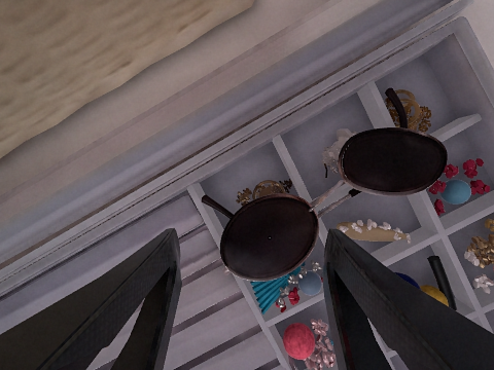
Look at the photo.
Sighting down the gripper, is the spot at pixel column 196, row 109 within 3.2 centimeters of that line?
No.
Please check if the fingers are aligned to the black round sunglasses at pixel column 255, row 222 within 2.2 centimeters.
Yes.
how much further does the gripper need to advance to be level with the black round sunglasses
The black round sunglasses are 2 centimeters ahead.
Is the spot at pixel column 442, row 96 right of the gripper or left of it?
Right, that's it.
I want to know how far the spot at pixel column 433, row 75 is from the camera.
I'd say 15 centimeters.
